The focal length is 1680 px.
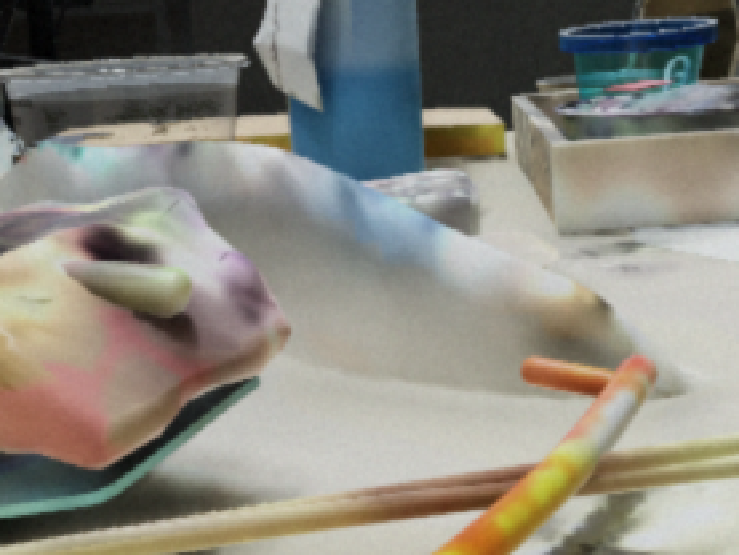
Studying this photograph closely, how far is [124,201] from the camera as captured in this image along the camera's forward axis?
0.35m

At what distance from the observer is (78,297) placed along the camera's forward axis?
0.30 meters

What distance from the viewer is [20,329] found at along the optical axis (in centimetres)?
28.2

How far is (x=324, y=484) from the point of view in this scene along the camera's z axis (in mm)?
338

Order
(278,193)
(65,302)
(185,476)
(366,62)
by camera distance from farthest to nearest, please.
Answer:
1. (366,62)
2. (278,193)
3. (185,476)
4. (65,302)

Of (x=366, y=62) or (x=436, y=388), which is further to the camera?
(x=366, y=62)

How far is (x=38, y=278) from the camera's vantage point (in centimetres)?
29.8

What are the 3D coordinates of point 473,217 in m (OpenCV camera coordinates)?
(0.037, -0.021, 0.597)

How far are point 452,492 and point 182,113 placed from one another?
1.602 ft

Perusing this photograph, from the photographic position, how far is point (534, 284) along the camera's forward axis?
0.36 metres

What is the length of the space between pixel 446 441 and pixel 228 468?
0.156 feet

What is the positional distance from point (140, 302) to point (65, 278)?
0.01 m

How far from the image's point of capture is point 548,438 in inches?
14.15

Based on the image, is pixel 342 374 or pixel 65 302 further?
pixel 342 374

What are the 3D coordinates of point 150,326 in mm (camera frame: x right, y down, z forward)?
(-39, 9, 297)

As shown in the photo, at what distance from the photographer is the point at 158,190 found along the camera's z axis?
13.57 inches

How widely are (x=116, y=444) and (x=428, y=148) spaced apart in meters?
0.63

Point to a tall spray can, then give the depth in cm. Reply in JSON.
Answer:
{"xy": [313, 46], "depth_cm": 76.8}
